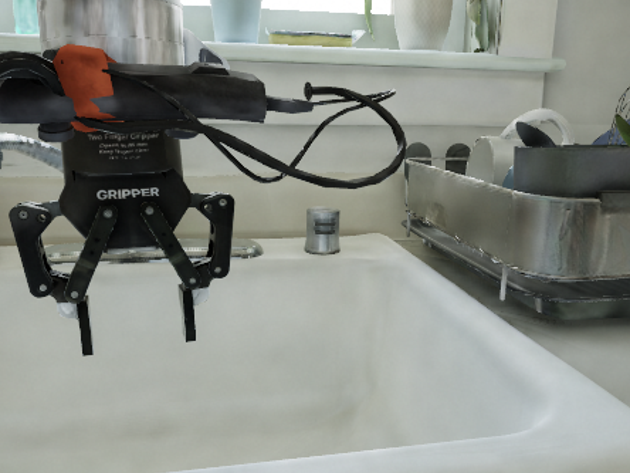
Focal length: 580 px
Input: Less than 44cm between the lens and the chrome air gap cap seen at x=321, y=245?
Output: No
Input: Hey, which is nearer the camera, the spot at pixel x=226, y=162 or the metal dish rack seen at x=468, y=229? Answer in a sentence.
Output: Of the spot at pixel x=226, y=162 and the metal dish rack seen at x=468, y=229, the lower depth value goes to the metal dish rack seen at x=468, y=229.
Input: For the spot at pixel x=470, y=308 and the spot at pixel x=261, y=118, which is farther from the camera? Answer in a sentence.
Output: Checking the spot at pixel x=470, y=308 against the spot at pixel x=261, y=118, the farther from the camera turns out to be the spot at pixel x=470, y=308.
